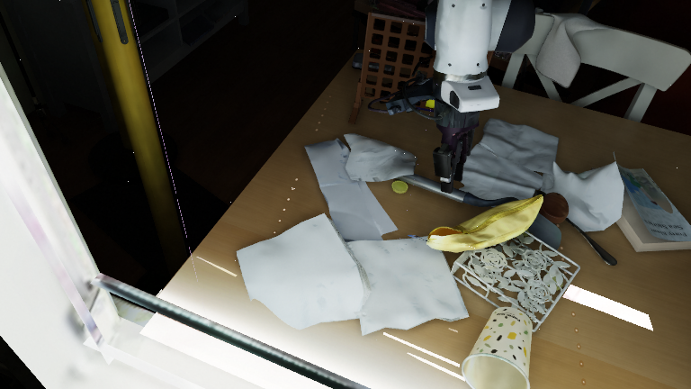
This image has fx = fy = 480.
Of the yellow pouch at (514, 213) and the barrier post at (127, 62), the one farther from the camera is the barrier post.
From the viewpoint of this photo, the white cloth is 120 cm away.
As the crow flies, the white cloth at (552, 63) to the barrier post at (127, 62) is 99 cm.
Between the chair at (623, 46) and the white floral napkin holder at (496, 268), the one more in the foreground is the white floral napkin holder.
The true length of the yellow pouch at (514, 213), not its pixel size, is 19 cm.
